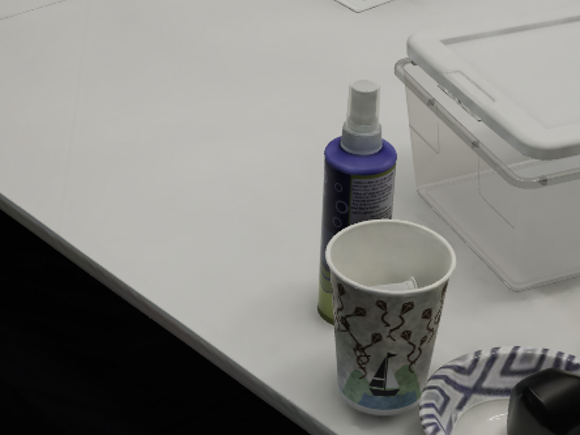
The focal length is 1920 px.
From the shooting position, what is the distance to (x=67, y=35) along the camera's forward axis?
177.2 centimetres

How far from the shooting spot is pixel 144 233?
1.506m

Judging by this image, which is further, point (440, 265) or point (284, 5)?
point (284, 5)

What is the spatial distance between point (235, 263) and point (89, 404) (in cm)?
99.3

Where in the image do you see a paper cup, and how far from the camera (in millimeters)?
(399, 350), 1288 millimeters

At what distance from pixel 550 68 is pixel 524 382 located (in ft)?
1.033

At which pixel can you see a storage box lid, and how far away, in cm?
(549, 89), 146.4 cm

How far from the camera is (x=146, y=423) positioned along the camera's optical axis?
2397 millimetres

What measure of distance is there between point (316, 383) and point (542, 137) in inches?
9.53

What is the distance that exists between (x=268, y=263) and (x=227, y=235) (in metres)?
0.048

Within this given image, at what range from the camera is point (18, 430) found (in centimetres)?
237.9

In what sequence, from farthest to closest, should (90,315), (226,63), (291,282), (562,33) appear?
1. (90,315)
2. (226,63)
3. (562,33)
4. (291,282)

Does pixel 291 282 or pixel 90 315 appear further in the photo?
pixel 90 315

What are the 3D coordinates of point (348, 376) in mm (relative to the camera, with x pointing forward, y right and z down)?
(1319, 40, 109)

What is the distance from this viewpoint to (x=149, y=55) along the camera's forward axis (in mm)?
1747

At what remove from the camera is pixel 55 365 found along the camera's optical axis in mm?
2490

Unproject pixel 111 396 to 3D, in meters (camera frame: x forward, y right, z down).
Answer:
(2.440, -0.225, 0.226)

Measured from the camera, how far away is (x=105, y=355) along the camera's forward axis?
2510mm

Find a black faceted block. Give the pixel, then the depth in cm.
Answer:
[562, 404], 126.7 cm

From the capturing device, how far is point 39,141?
1.615m
